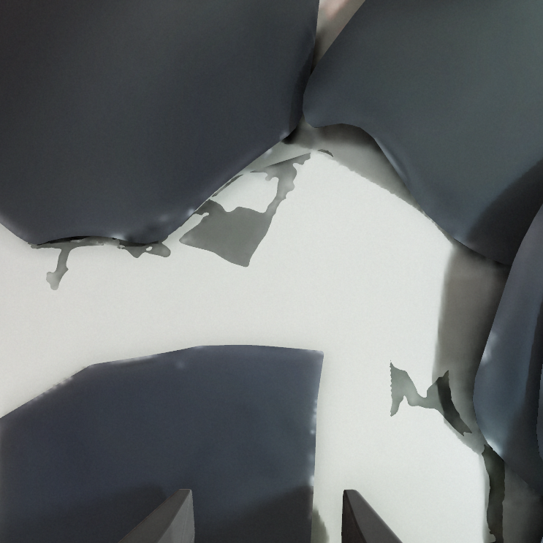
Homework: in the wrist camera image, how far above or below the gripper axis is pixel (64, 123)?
0.085 m up
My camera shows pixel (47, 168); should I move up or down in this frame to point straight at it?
up
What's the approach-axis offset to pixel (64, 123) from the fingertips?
about 0.056 m
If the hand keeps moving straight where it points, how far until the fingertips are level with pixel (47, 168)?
about 0.058 m
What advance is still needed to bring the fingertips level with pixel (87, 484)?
about 0.011 m
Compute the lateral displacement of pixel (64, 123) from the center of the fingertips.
0.061 m left
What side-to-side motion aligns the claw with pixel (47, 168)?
0.068 m left
